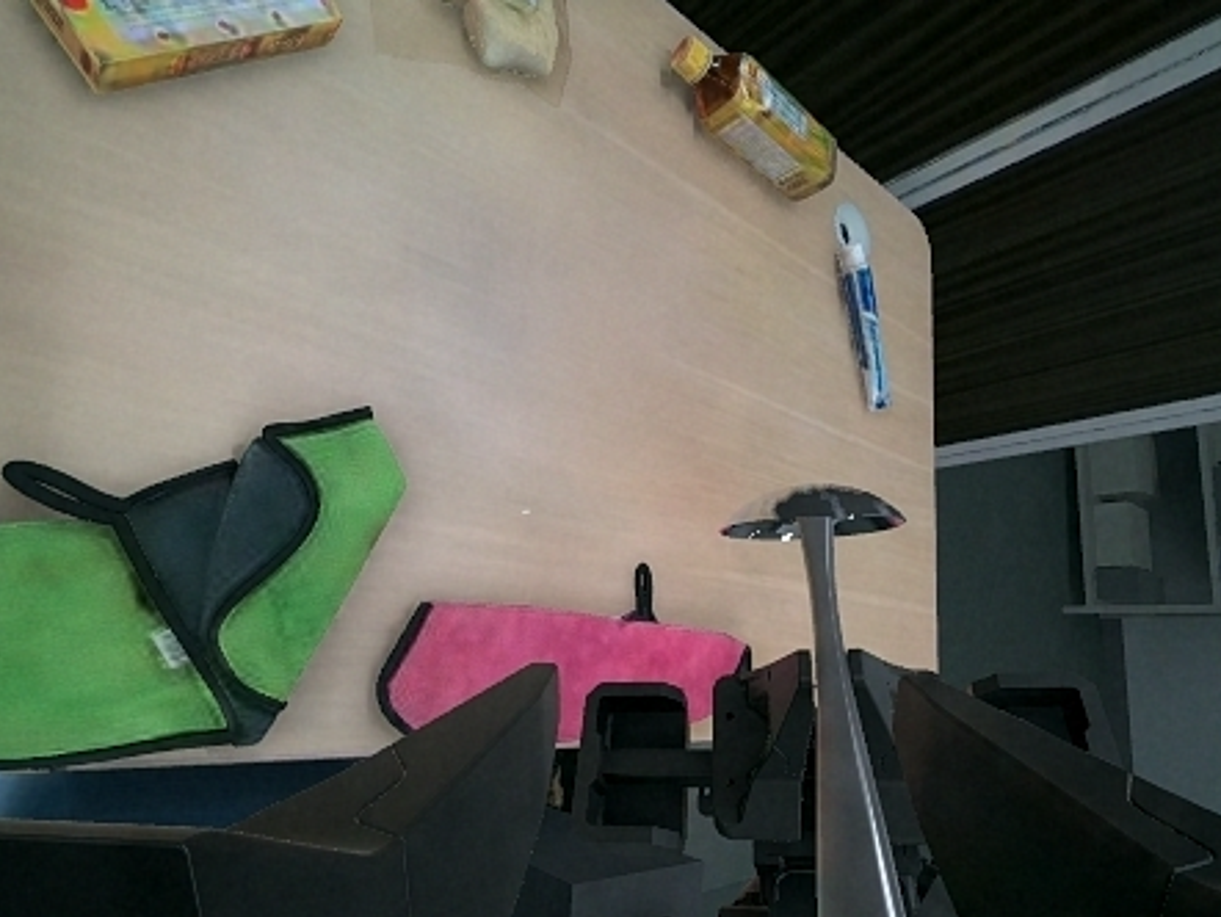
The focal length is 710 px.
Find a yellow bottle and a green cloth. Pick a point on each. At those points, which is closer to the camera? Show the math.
Yellow bottle: pixel (791, 133), depth ≈ 71.0 cm
Green cloth: pixel (139, 622), depth ≈ 36.0 cm
Depths: 36.0 < 71.0
Closer to the camera: green cloth
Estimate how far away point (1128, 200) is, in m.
1.015
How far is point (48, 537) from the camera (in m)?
0.335
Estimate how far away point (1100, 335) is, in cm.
118.9
